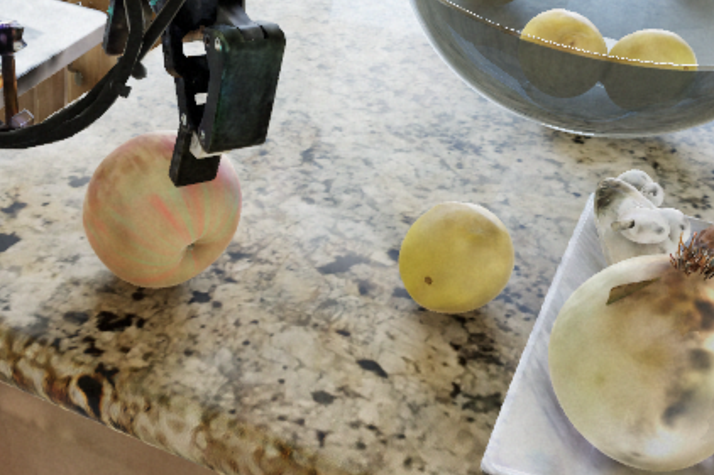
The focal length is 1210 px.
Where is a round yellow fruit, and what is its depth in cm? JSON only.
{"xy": [435, 272], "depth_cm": 61.8}
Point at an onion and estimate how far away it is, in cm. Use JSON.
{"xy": [664, 377], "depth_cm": 49.5}
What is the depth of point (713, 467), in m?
0.550
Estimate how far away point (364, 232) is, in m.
0.712
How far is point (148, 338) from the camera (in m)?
0.608
